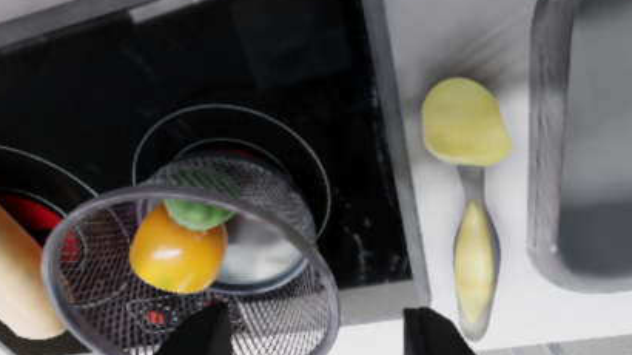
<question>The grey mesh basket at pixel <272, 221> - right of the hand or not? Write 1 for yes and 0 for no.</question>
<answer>0</answer>
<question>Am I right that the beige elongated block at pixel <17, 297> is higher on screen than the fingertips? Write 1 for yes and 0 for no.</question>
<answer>1.</answer>
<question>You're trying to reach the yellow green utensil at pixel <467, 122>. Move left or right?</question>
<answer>Should be right.</answer>
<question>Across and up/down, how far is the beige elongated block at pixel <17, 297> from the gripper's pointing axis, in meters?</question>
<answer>Move 0.139 m left and 0.032 m down.</answer>
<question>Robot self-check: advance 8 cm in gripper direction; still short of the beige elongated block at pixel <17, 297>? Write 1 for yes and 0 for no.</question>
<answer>0</answer>
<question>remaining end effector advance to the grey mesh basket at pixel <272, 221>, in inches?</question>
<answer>0.7 in ahead.</answer>
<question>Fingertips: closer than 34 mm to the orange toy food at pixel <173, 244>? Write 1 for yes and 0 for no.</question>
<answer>0</answer>
